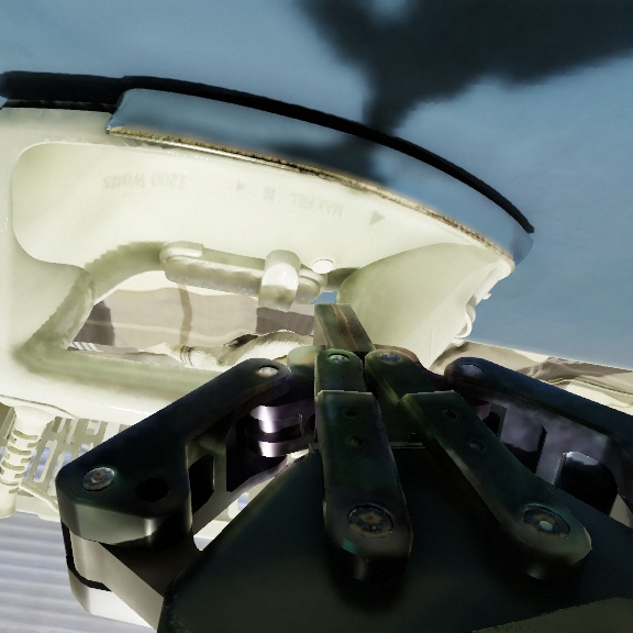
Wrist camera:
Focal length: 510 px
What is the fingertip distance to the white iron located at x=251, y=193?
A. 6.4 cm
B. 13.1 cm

A

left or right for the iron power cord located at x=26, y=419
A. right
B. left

B

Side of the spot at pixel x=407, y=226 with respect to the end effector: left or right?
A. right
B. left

A

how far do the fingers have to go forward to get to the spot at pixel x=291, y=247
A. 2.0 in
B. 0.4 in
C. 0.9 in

A

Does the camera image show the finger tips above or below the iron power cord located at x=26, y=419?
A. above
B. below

A

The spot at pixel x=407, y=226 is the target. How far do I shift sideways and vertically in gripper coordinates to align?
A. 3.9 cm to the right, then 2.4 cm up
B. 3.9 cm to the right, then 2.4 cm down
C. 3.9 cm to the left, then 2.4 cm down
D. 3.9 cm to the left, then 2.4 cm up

A

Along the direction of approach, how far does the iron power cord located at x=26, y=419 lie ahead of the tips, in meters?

0.014 m

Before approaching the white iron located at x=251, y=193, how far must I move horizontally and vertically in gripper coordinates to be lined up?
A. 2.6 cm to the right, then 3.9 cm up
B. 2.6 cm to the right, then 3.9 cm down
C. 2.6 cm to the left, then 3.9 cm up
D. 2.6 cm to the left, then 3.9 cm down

C

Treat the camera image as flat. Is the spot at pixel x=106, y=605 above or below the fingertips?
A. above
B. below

B

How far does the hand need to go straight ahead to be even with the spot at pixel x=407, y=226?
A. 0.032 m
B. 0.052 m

B

